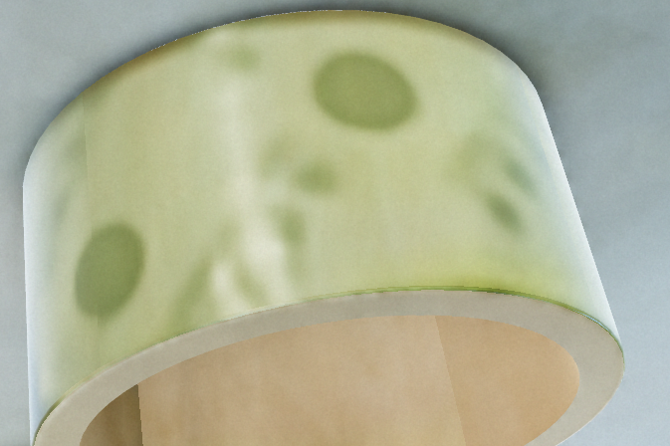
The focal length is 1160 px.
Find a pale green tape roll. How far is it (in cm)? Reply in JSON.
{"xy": [231, 235], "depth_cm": 14.5}
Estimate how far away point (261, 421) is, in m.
0.216
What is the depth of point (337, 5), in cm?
16.3
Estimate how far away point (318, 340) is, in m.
0.226
